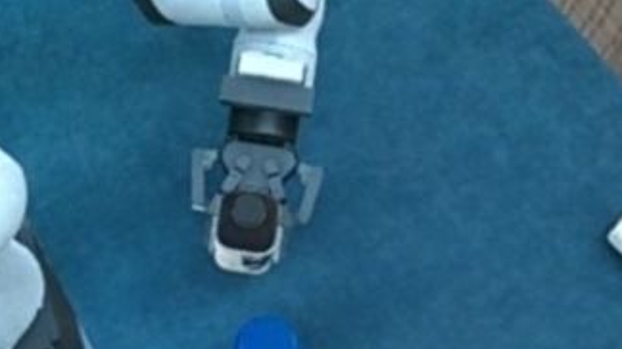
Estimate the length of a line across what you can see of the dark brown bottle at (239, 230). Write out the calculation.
Actual size ≈ 5.7 cm
Opposite edges: (215, 227), (276, 236)
Size in the image = √((276 − 215)² + (236 − 227)²) = 62 px
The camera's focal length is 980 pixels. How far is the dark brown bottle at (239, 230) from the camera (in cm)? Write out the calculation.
Depth = focal length × actual size / size in the image = 980 × 5.7 / 62 = 90.1 cm
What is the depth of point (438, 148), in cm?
116.6
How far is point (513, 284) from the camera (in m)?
1.08
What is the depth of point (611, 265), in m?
1.09
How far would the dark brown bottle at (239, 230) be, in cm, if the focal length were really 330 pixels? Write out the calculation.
Depth = focal length × actual size / size in the image = 330 × 5.7 / 62 = 30.3 cm
